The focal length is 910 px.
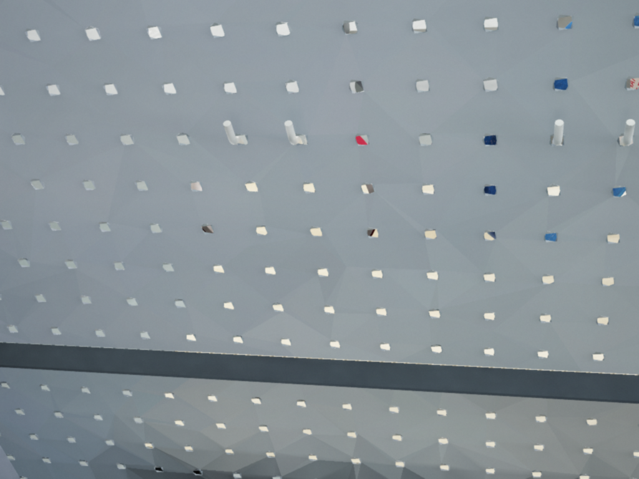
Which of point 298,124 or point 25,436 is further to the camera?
point 25,436

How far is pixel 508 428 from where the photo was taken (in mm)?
474

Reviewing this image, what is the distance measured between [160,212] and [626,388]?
230 millimetres

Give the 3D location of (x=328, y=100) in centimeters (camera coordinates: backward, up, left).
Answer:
(-35.2, 5.4, -0.4)

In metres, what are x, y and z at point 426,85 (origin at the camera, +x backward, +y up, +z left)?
(-1.925, 0.326, -0.226)

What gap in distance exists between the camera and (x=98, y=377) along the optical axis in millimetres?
504

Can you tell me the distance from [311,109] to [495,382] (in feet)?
0.550

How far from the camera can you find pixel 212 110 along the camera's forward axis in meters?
0.365

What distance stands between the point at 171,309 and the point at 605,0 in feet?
0.829

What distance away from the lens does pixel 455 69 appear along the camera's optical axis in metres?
0.334

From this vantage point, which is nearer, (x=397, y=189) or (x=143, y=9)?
(x=143, y=9)

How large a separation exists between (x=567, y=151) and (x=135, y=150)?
0.177 m

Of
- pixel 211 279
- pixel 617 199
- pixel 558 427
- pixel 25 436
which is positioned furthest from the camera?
pixel 25 436

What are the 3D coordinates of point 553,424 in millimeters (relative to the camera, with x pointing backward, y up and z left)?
(-466, -95, -120)

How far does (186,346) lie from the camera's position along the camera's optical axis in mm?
472

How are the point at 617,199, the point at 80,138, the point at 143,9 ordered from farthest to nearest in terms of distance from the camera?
the point at 80,138 > the point at 617,199 > the point at 143,9

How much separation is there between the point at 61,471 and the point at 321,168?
1.042ft

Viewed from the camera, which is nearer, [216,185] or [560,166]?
[560,166]

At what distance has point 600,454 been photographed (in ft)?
1.563

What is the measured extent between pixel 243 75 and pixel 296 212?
71 mm

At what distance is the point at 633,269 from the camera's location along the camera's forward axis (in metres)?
0.385

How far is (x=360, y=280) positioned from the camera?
0.417 metres

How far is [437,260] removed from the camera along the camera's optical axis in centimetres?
40.1
